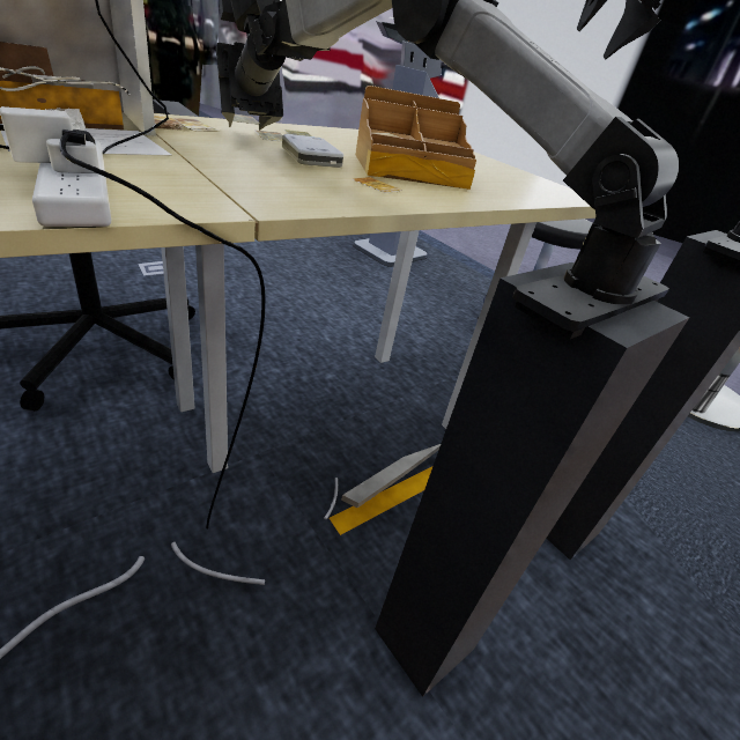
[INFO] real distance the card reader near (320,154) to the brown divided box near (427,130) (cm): 23.6
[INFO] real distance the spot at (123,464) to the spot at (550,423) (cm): 103.8
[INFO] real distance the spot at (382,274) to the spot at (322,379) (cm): 95.3
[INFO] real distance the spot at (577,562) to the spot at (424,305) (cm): 126.9
